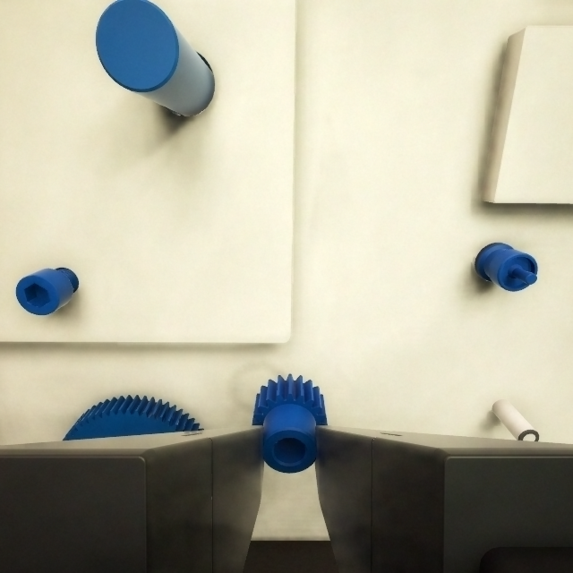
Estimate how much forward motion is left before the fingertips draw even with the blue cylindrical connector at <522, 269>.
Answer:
1.8 cm
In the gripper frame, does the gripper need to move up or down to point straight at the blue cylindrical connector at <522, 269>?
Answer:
up
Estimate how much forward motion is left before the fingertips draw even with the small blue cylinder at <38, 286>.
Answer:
0.8 cm
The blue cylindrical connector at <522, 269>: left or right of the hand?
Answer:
right
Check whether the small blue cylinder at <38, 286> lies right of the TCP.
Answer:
no
